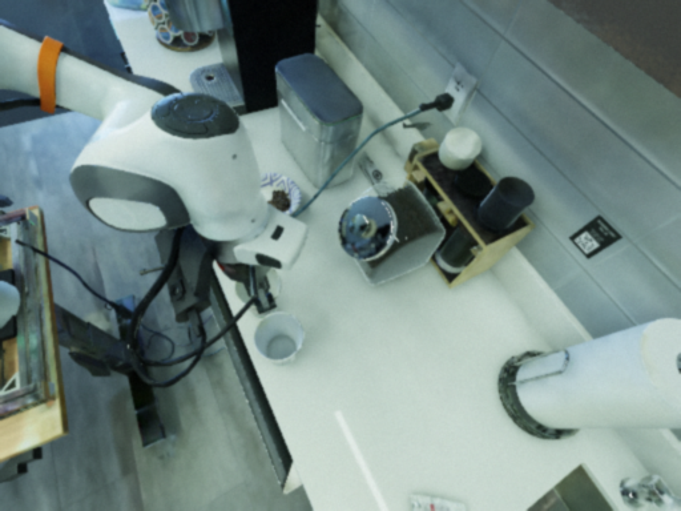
[request] Width of the dark cylindrical container located at x=502, y=217 greater than 9 centimeters? Reply YES or NO.
[reply] NO
[request] I'd like the distance from the camera to the silver metal bin located at x=315, y=108. (in cm)
[reply] 74.0
[request] For the log: distance between the silver metal bin located at x=315, y=108 and the wooden shelf organizer located at x=426, y=153, in cm?
[reply] 26.0
[request] To pick up the paper cup located at x=278, y=346, how wide is it across, in cm?
[reply] 8.8
[request] What's the distance from my viewpoint to the wooden shelf organizer located at x=426, y=153, in cm?
[reply] 73.7
